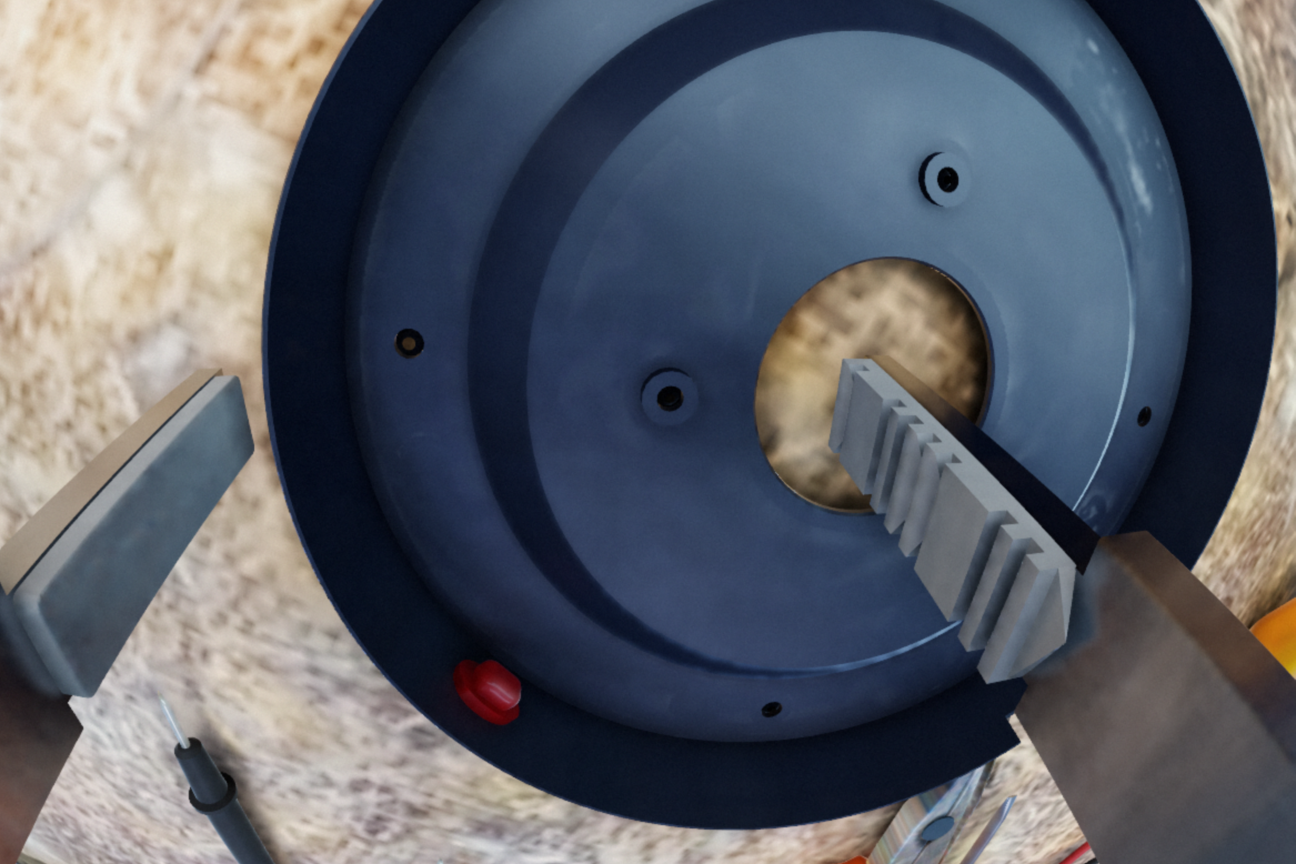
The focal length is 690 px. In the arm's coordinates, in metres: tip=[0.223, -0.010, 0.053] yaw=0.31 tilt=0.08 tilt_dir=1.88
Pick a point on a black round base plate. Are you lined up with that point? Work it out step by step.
Black round base plate: at (670, 73)
Where the gripper would land: (541, 391)
Error right in the picture: about 0.016 m
Error up in the picture: about 0.039 m
Picture right, in the arm's axes = (cos(yaw), sin(yaw)) = (cos(0.31), sin(0.31)) = (0.952, 0.305)
Picture up, in the arm's axes = (-sin(yaw), cos(yaw)) = (-0.305, 0.952)
Move = error right * picture right + error up * picture up = 0.016 * (0.952, 0.305) + 0.039 * (-0.305, 0.952) = (0.003, 0.042) m
Target = tip + move = (0.223, -0.010) + (0.003, 0.042) = (0.226, 0.032) m
Distance to move = sqrt(0.003^2 + 0.042^2) = 0.042 m
Lined up (within 0.02 m)? 0.042 >= 0.02, so no
